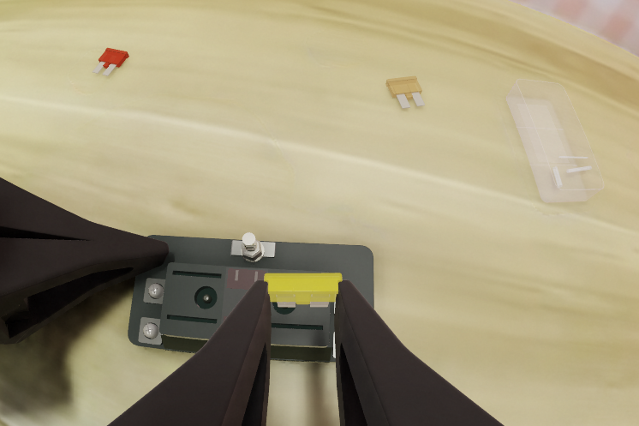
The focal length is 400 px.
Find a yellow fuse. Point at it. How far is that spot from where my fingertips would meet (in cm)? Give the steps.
Where the fingertips would meet: pixel (302, 299), depth ≈ 9.6 cm
Yellow fuse: pixel (317, 292), depth ≈ 8.9 cm
Forward = object depth − fingertip depth = 8.9 − 9.6 = -0.7 cm
Right of the fingertips ≈ 0.3 cm
Down from the fingertips ≈ -0.3 cm
Total distance = √(forward² + right² + down²) = √((-0.7)² + 0.3² + (-0.3)²) = 0.8 cm
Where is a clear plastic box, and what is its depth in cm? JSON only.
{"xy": [548, 146], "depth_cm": 19.3}
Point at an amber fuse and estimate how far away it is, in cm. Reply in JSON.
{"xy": [403, 93], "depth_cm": 19.9}
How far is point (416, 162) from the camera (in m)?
0.186
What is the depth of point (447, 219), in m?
0.175
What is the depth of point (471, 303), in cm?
15.9
